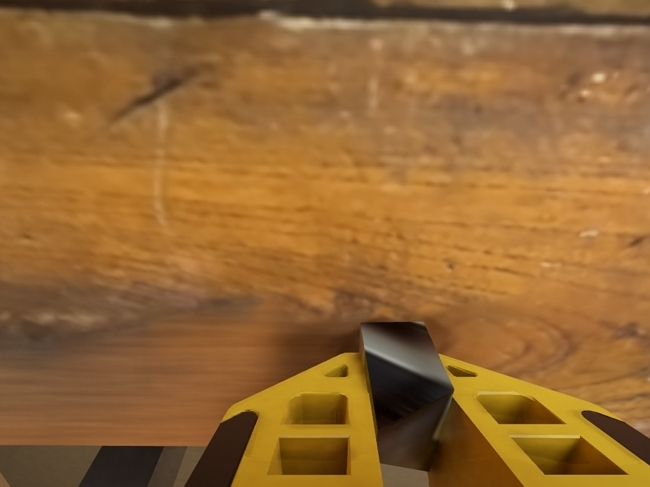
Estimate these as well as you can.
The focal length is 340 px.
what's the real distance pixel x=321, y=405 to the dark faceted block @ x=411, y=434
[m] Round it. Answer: 0.02 m
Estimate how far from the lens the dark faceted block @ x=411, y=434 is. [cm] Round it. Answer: 6 cm
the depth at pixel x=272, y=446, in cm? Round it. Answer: 5 cm
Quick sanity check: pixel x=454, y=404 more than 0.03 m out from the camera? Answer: yes
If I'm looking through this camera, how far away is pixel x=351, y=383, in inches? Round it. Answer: 3 in
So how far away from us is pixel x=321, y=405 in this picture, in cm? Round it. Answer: 7 cm
